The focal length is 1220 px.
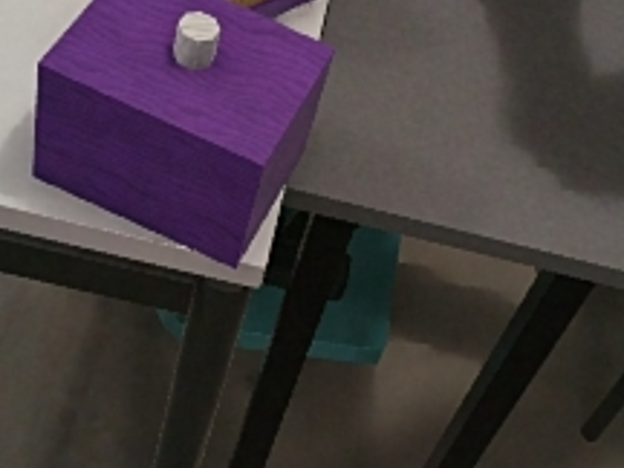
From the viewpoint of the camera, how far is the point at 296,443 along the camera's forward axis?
5.103 ft

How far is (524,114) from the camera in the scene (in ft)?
2.941

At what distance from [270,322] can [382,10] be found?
2.412 feet

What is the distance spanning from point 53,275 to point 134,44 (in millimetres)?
173

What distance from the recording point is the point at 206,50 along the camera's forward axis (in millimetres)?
706

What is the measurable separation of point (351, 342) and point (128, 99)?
95.0cm

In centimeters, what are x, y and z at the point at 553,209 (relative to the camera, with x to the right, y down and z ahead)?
(16.9, -1.7, 84.8)

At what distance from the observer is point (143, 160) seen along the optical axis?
2.378 feet

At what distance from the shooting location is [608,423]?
158.9 cm

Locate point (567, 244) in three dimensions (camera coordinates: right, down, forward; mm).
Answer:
(176, 7, 832)

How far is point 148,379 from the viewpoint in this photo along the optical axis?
1.569m

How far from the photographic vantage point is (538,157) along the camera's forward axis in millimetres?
874

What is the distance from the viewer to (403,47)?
0.912 m
